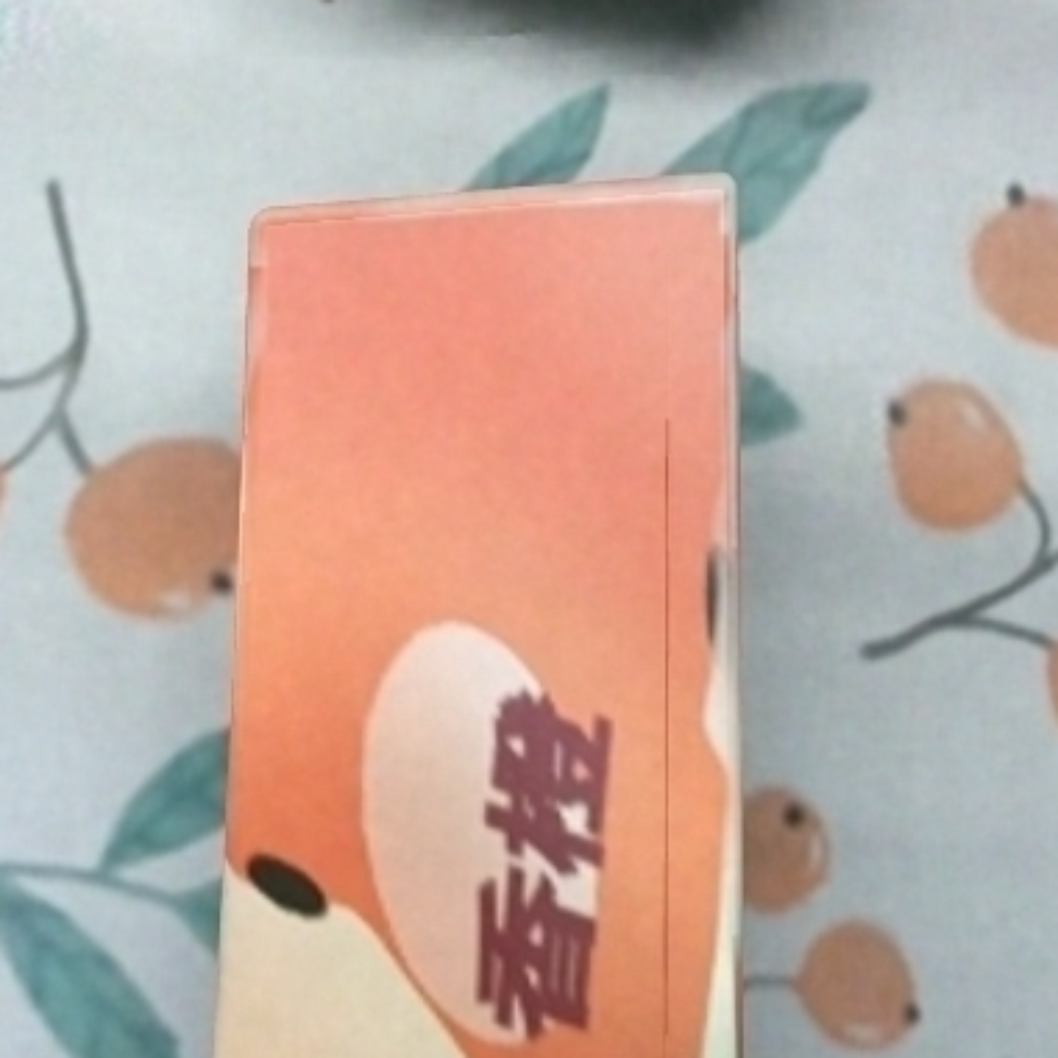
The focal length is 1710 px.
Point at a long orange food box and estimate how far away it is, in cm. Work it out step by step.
Position in the image: (480, 973)
Opposite edges: (231, 723), (743, 723)
Apparent size = 743 − 231 = 512 px
Actual size ≈ 4.8 cm
Distance = focal length × actual size ÷ apparent size = 1710 × 4.8 ÷ 512 = 16.0 cm
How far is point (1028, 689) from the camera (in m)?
0.244
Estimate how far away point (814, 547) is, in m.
0.246
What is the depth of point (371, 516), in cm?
16.3
